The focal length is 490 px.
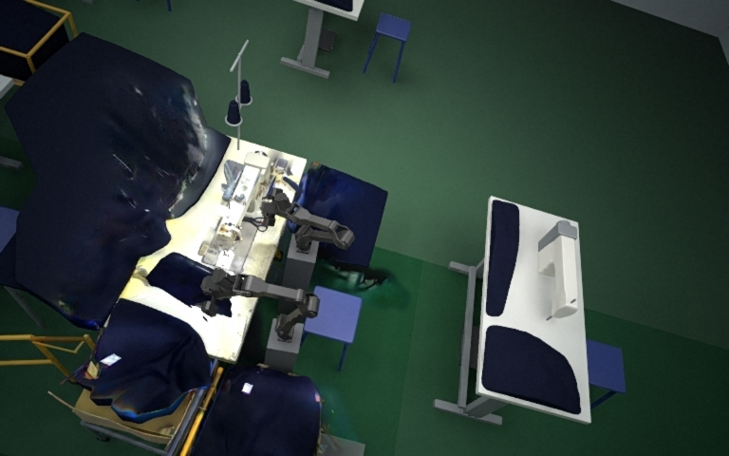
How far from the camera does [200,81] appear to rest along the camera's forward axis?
3844 millimetres

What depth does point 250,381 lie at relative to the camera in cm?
219.8

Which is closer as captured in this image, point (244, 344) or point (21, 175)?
point (244, 344)

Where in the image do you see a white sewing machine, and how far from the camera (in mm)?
[226,241], 2187 mm

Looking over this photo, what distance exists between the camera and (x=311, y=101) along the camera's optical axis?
157.29 inches

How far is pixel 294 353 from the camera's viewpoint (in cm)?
217.6

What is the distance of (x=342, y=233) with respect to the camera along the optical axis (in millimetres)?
2210

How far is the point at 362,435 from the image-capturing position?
2716 mm

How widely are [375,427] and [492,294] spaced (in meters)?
1.00

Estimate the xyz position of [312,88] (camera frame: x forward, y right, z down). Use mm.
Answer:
(4073, -428, -1150)

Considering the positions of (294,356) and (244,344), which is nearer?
(294,356)

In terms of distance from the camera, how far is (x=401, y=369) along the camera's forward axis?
296.8 cm

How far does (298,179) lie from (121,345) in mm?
1179

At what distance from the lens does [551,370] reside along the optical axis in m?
2.33

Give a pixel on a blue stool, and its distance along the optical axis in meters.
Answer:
(337, 311), 2.604 meters

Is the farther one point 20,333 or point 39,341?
point 20,333

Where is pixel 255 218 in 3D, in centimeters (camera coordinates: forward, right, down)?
(247.3, -54.5, -4.5)

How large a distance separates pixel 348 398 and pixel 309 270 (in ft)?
2.76

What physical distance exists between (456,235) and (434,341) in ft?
2.80
